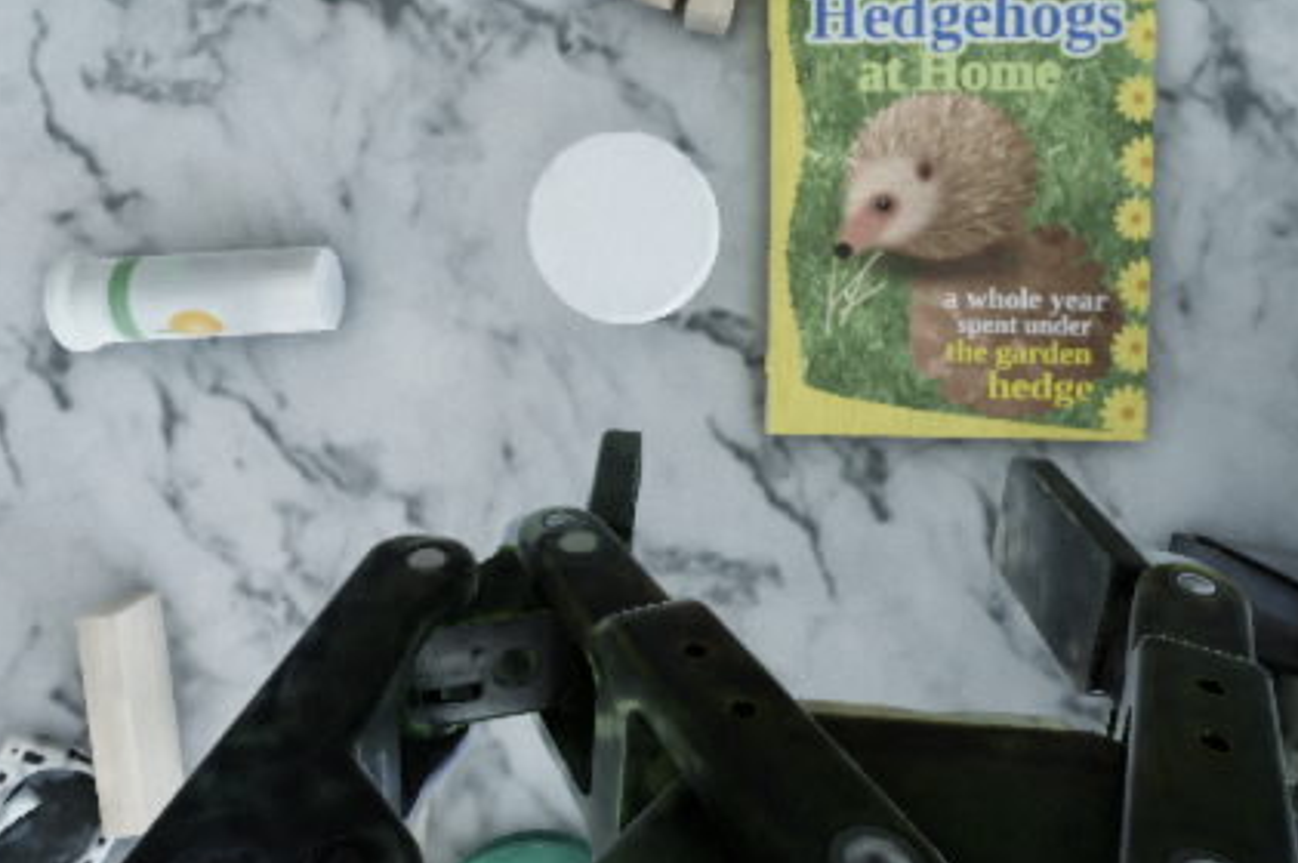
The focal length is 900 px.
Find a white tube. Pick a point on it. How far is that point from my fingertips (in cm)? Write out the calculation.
Where the fingertips would meet: pixel (812, 477), depth ≈ 16.8 cm
White tube: pixel (140, 291), depth ≈ 29.5 cm
Ahead = object depth - fingertip depth = 29.5 - 16.8 = 12.7 cm
Right of the fingertips ≈ -19.7 cm
Down from the fingertips ≈ -3.7 cm
Straight-line distance = √(ahead² + right² + down²) = √(12.7² + (-19.7)² + (-3.7)²) = 23.7 cm
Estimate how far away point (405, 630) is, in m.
0.097
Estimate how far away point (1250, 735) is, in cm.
8.2
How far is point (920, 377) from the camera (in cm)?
30.8
